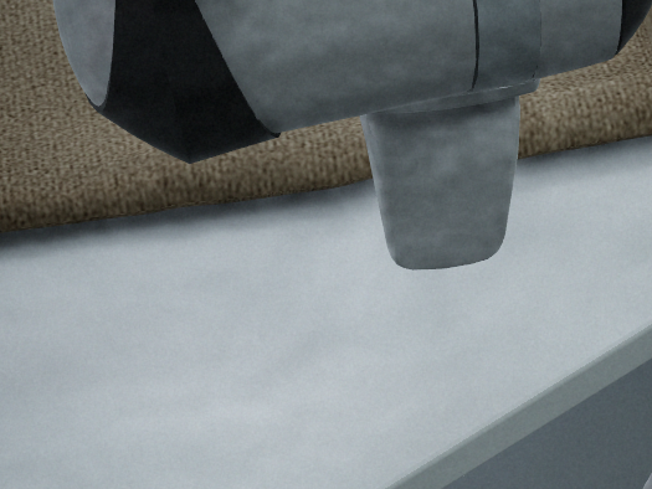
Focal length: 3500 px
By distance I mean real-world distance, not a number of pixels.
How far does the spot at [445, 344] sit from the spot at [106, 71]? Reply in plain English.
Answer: Straight-line distance, the spot at [106, 71] to the spot at [445, 344]: 0.28 m.
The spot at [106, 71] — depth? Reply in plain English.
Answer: The camera is separated from the spot at [106, 71] by 1.00 m.
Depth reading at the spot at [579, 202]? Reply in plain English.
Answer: Measured from the camera, the spot at [579, 202] is 1.29 m away.
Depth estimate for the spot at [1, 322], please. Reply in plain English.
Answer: The spot at [1, 322] sits 1.26 m from the camera.
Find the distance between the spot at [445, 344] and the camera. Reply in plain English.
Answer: From the lens, the spot at [445, 344] is about 1.25 m away.
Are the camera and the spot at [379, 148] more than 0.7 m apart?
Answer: Yes
